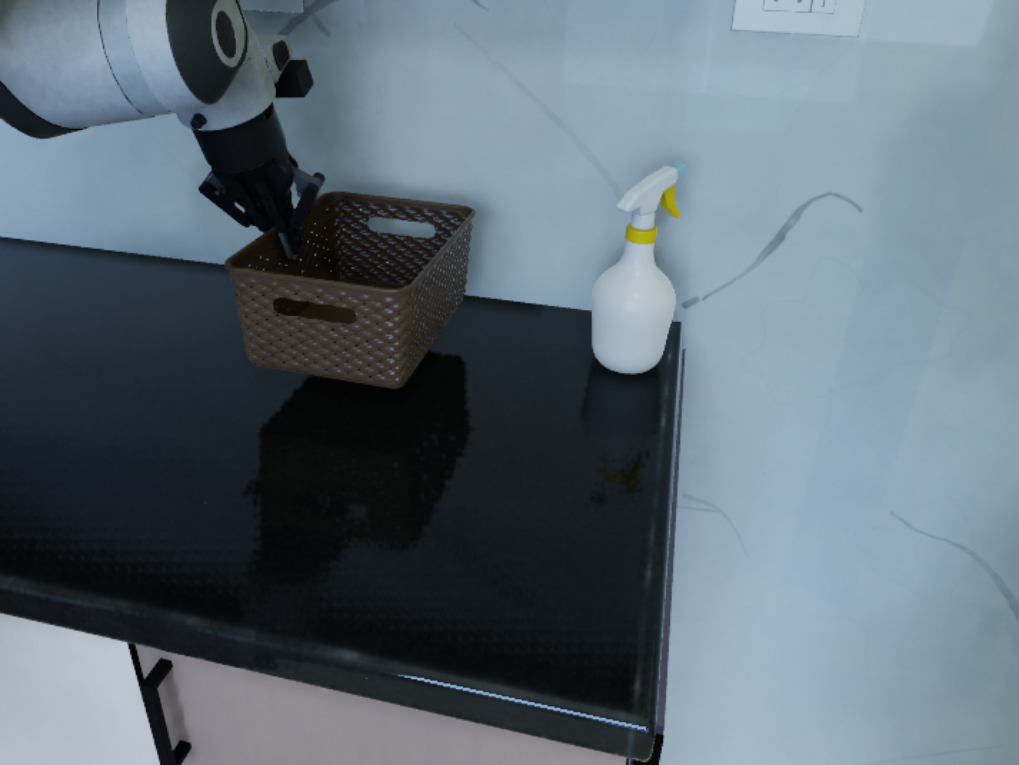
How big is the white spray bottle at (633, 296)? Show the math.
Physical span: about 13.7 cm
Edge pixels: (633, 243), (633, 372)
Span in the image = 372 - 243 = 129 px
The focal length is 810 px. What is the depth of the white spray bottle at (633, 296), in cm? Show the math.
Depth = focal length * physical span / span in the image = 810 * 13.7 / 129 = 86.0 cm
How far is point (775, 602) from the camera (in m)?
1.128
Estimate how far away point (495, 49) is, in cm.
88.1
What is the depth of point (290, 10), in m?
0.909
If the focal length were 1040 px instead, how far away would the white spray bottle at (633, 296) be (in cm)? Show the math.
Depth = focal length * physical span / span in the image = 1040 * 13.7 / 129 = 110.4 cm
